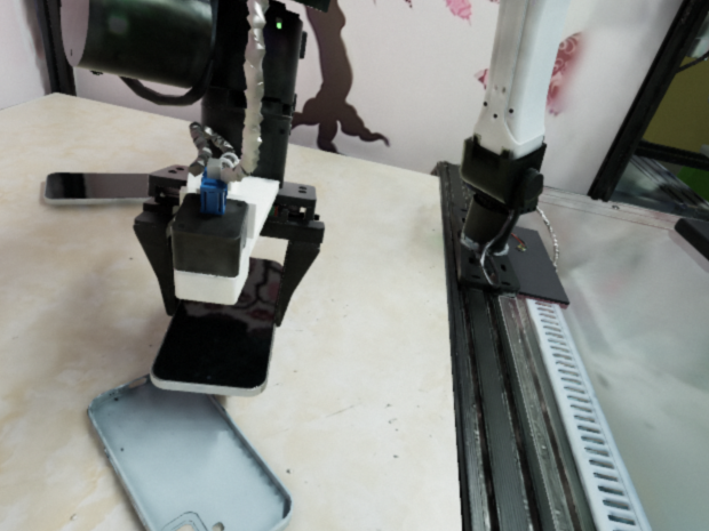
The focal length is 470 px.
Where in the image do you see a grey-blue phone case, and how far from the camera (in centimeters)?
(165,477), 28.9 centimeters

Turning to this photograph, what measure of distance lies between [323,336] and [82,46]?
0.285 meters

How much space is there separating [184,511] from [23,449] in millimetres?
112

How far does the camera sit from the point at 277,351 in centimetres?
40.1

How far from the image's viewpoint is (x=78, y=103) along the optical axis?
805 mm

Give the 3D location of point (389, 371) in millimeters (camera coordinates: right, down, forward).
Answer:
(30, 93, 405)

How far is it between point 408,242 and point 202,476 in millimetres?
388

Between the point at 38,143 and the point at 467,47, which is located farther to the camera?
the point at 467,47

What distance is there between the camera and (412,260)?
0.568 meters

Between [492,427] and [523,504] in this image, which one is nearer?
[523,504]

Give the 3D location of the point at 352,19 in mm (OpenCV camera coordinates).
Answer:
(-3, -411, 779)

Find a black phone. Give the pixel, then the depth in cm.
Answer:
(68, 188), 54.2 cm

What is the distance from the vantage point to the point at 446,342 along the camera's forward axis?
1.485 feet

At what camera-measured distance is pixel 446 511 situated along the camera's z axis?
1.012ft

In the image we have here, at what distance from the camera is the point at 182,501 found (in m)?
0.279

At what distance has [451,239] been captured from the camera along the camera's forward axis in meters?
0.630

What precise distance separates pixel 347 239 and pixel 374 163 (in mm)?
280

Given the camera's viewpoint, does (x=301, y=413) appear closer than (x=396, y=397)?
Yes

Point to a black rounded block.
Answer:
(708, 236)

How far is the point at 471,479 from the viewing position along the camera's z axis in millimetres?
330
